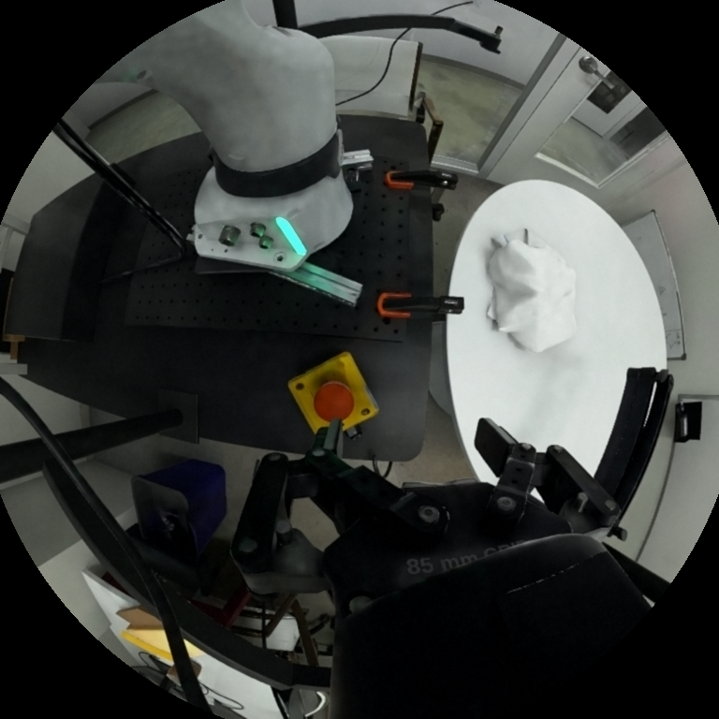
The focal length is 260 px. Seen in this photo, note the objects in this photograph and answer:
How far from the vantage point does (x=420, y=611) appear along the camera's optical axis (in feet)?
0.091

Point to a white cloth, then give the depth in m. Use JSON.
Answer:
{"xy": [545, 279], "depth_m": 0.343}

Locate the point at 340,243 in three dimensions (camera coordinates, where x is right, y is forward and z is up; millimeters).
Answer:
(-26, 330, 154)

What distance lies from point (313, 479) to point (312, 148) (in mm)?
224

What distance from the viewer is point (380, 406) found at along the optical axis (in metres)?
0.337

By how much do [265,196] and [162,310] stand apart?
0.853 feet

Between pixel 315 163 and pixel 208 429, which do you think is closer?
pixel 315 163

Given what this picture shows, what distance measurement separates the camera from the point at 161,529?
2.465 ft

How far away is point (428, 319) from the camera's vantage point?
0.342 m

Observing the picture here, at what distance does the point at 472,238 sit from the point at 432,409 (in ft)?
2.736

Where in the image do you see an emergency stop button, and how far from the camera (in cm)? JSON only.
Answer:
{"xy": [324, 398], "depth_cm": 23.1}

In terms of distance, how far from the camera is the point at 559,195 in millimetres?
451

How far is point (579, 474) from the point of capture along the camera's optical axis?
3.11 inches

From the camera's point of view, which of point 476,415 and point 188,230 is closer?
point 188,230

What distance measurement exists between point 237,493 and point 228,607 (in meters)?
0.595

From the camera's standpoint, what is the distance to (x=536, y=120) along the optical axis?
0.653 m

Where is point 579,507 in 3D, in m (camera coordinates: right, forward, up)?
(0.085, 0.065, -0.057)

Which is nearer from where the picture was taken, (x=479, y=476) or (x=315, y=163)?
(x=315, y=163)

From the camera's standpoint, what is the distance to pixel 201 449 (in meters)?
1.070
